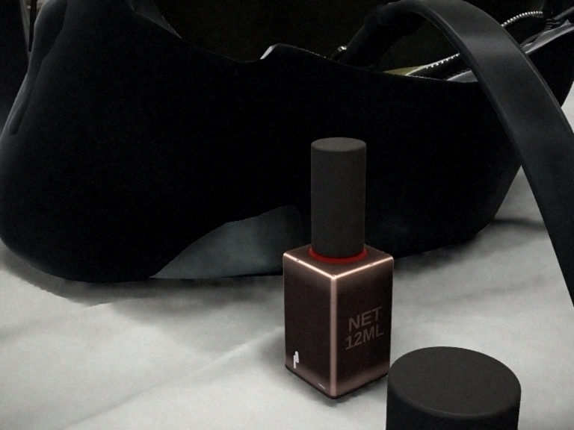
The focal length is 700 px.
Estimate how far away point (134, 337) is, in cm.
26.8
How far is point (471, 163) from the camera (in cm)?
29.0
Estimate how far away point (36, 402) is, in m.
0.24
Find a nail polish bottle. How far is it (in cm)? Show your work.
Position in the image: (328, 321)
Endpoints: (338, 259), (338, 398)
Apparent size = 398 - 259 = 139 px
Actual size ≈ 4.5 cm
Depth = focal length · actual size / apparent size = 700 · 4.5 / 139 = 22.7 cm
